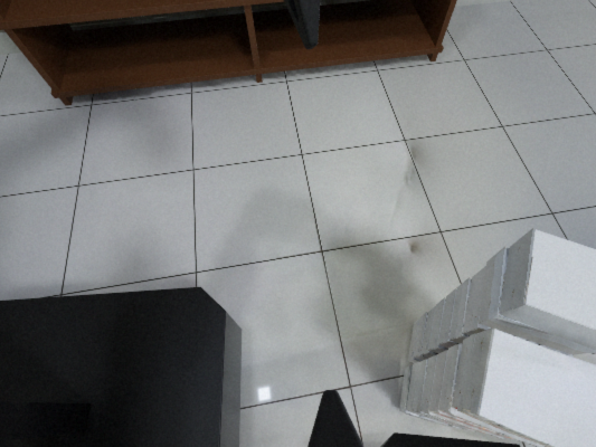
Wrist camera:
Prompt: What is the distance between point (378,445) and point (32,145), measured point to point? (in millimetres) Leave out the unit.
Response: 1561

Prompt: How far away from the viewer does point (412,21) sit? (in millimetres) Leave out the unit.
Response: 1557

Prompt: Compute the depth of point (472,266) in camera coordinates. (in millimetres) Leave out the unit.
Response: 1085

